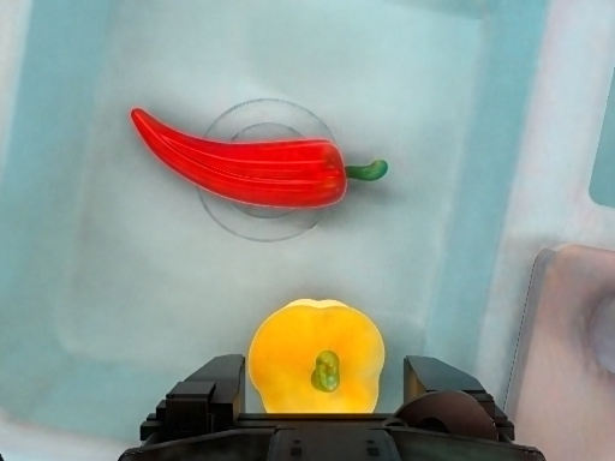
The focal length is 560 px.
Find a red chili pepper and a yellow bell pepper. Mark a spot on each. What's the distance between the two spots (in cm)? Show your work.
Red chili pepper: pixel (315, 183), depth ≈ 21.6 cm
Yellow bell pepper: pixel (324, 339), depth ≈ 19.8 cm
Difference across the image ≈ 5.7 cm
Depth difference = 21.6 - 19.8 = 1.8 cm
Total distance = √(difference across the image² + depth difference²) = √(5.7² + 1.8²) = 6.0 cm
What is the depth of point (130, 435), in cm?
19.1
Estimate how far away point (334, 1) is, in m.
0.239
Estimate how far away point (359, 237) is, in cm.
24.4
